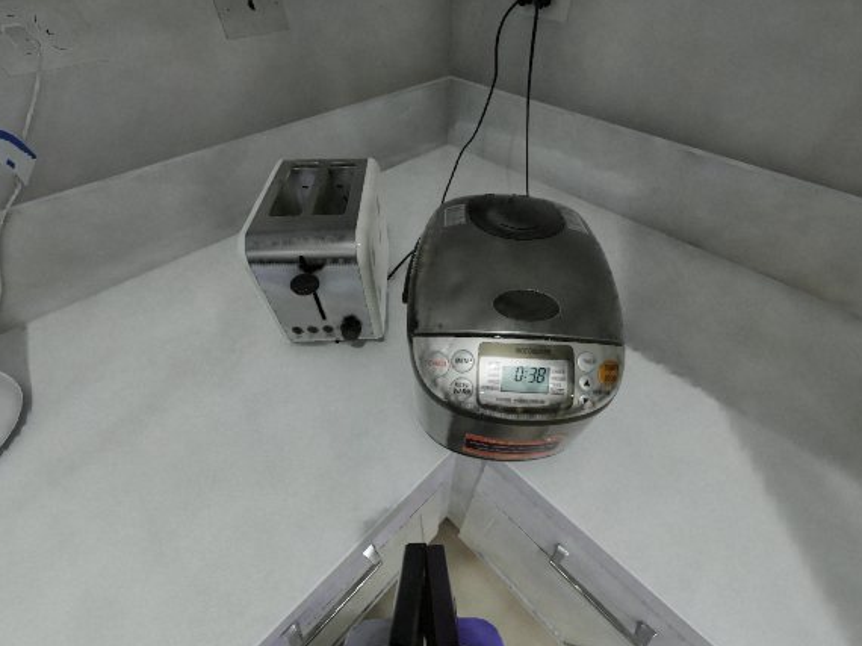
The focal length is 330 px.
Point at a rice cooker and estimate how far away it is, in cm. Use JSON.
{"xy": [487, 324], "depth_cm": 29.9}
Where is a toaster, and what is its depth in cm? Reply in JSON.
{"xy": [328, 241], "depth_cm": 38.3}
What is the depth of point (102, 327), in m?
0.549
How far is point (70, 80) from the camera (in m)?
0.458
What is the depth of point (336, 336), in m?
0.496
